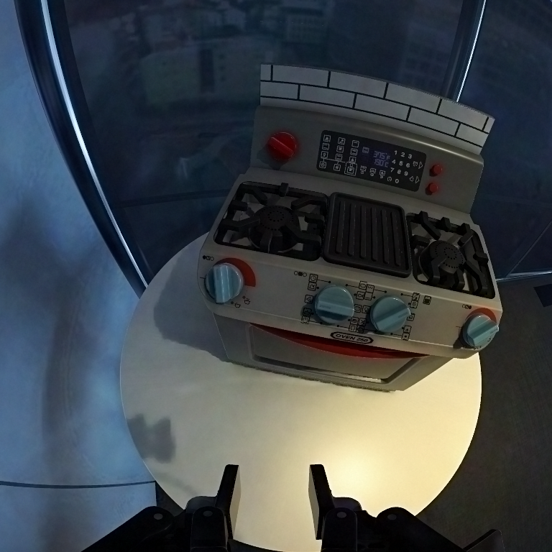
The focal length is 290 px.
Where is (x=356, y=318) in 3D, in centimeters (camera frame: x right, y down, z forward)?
(8.6, 4.5, 29.6)

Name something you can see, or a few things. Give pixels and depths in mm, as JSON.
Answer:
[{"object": "grey toy stove", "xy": [343, 295], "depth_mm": 285}]

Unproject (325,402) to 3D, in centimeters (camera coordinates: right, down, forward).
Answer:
(10.3, 26.5, 55.7)

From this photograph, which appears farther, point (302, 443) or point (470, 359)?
point (470, 359)

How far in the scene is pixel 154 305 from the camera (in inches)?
26.79

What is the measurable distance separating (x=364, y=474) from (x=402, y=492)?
0.100 metres

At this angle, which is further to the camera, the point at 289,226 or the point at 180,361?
the point at 180,361

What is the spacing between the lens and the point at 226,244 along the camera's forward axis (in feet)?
1.058

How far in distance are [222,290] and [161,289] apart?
0.490 m

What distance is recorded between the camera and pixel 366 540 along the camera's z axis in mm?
70

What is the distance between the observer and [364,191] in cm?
38.5

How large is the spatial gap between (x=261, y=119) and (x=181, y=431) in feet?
1.927

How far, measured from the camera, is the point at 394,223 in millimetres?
338

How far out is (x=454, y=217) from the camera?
365 millimetres

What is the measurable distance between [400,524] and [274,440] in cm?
50.1

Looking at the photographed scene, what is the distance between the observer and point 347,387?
576 mm

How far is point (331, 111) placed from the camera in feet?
1.188
